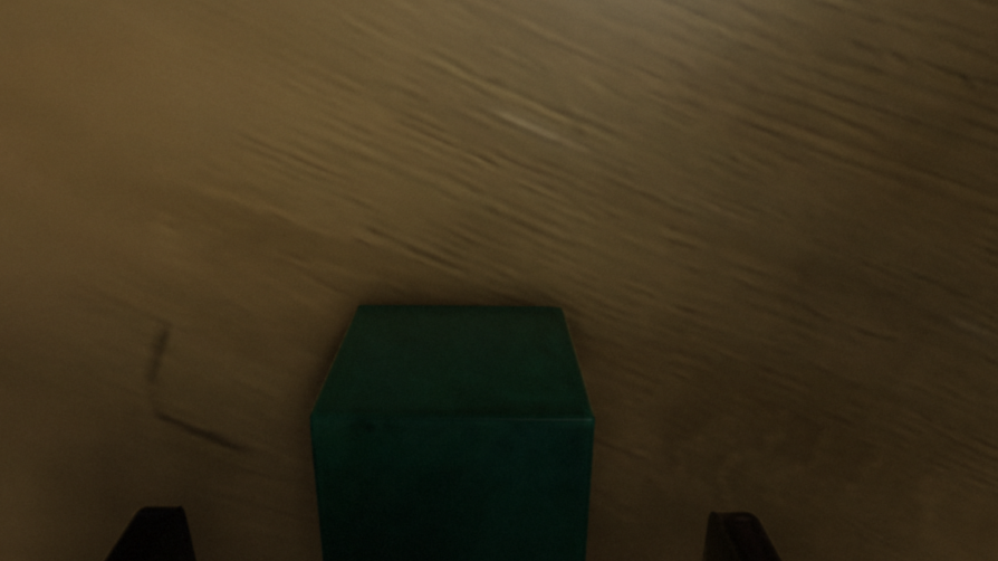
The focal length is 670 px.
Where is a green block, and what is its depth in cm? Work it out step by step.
Position in the image: (466, 463)
Edges: (313, 469), (591, 469)
Apparent size = 591 - 313 = 278 px
True size ≈ 4.9 cm
Distance from the camera = focal length * true size / apparent size = 670 * 4.9 / 278 = 11.8 cm
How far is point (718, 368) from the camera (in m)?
0.170
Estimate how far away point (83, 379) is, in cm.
17.1
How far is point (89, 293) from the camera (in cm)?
16.3
